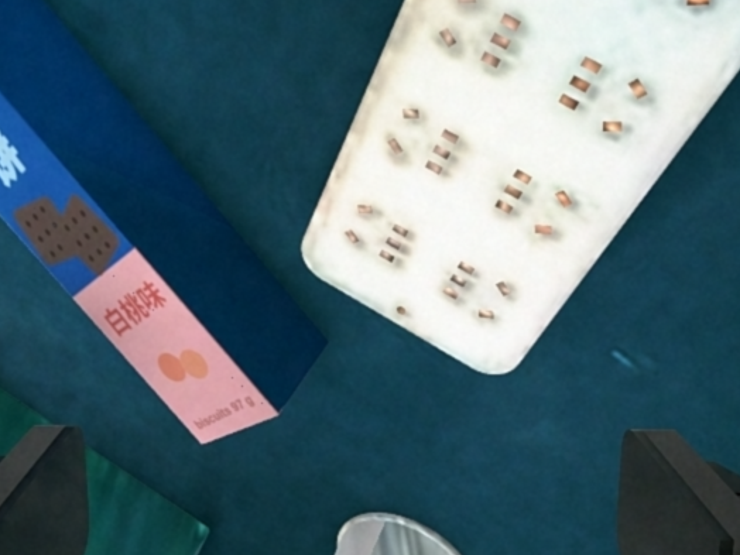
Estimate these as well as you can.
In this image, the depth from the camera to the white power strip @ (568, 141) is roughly 27.7 cm.
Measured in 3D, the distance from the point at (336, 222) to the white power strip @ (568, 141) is 9.0 cm.
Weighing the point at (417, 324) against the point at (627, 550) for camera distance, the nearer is the point at (627, 550).
